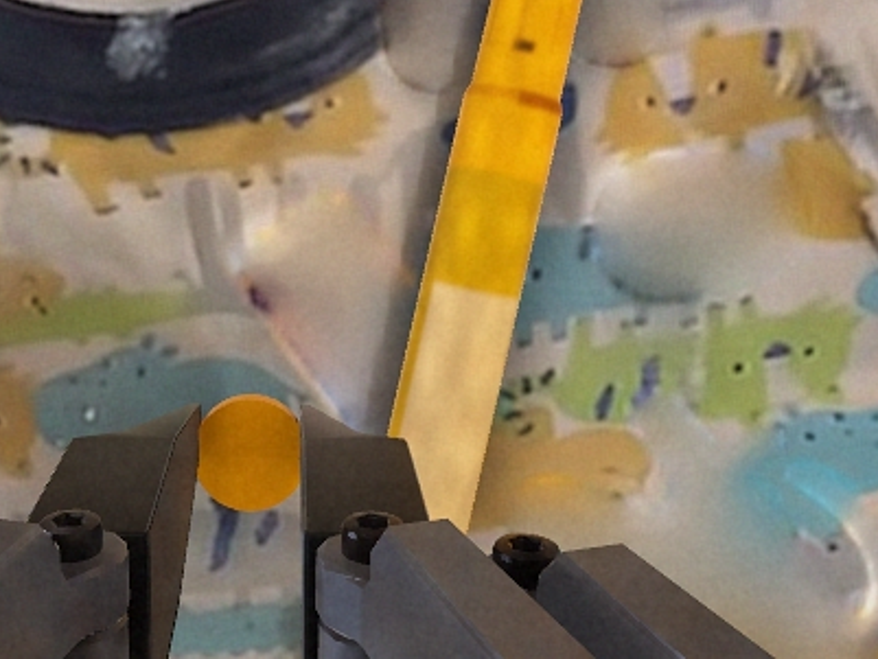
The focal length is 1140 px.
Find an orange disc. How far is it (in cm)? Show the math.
Position in the image: (230, 452)
Edges: (248, 394), (248, 512)
Apparent size = 512 − 394 = 118 px
Real size ≈ 1.7 cm
Depth = focal length × real size / apparent size = 1140 × 1.7 / 118 = 16.4 cm
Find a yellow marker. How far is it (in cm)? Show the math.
Position in the image: (520, 95)
Edges: (448, 160), (547, 183)
Apparent size = √((547 − 448)² + (183 − 160)²) = 102 px
Real size ≈ 1.6 cm
Depth = focal length × real size / apparent size = 1140 × 1.6 / 102 = 17.9 cm
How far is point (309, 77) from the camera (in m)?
0.196
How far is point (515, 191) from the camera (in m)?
0.184
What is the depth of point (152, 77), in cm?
19.6
